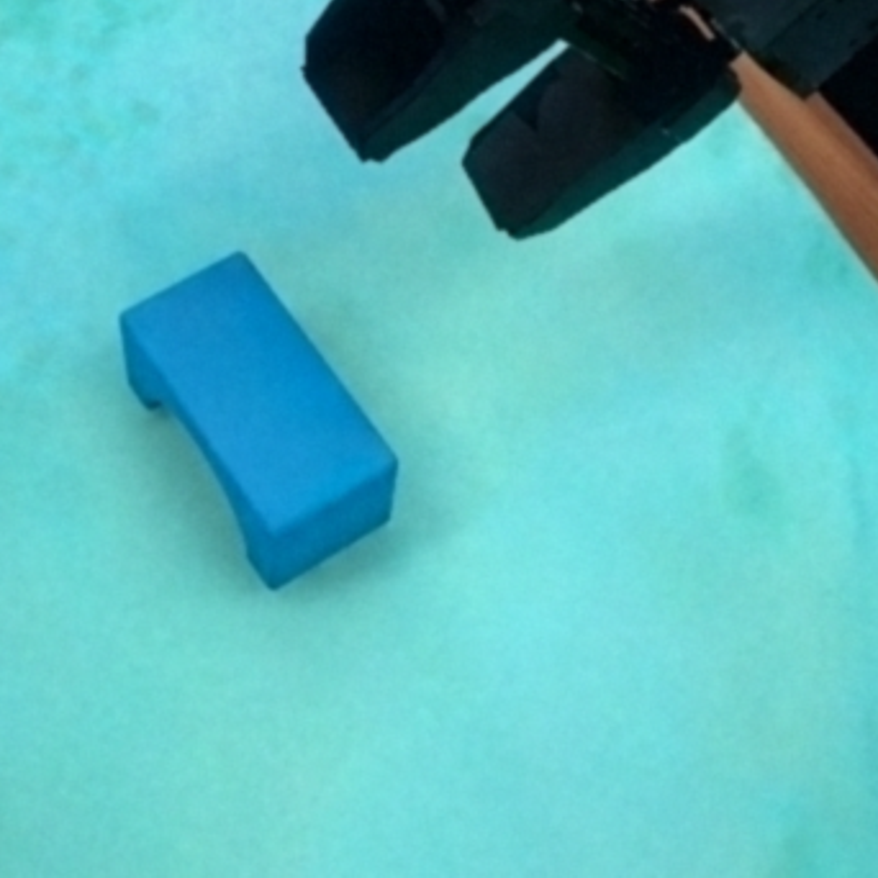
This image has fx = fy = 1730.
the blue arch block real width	0.03 meters
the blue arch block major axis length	0.06 meters
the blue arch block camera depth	0.34 meters
